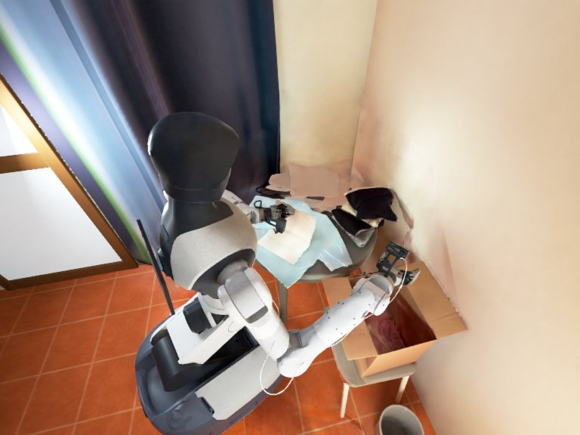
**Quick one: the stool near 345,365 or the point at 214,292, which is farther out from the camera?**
The stool near 345,365.

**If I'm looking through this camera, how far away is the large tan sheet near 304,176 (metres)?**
It's 1.71m away.

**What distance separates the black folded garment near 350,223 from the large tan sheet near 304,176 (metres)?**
Straight line: 0.49m.

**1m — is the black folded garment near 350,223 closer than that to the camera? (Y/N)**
N.

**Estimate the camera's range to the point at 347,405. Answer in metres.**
Maybe 1.48m.

